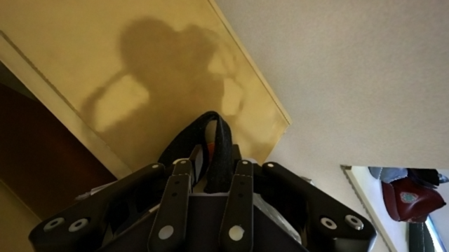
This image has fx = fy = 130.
How much does the wrist need to advance for the fingertips to be even with the surface at <43, 183>? [m] Tell me briefly. About 0.046 meters along the axis.
How much space is there between your fingertips and the surface at <431, 23>? [m] Tell me briefly. 0.425 meters away.
In gripper-forward terms, how far away is the surface at <340, 68> from the tips? [m] Tell me briefly. Roughly 0.227 meters.
On which side, left or right, of the fingers is the surface at <43, 183>? Tell me briefly. Left, judging by the image.
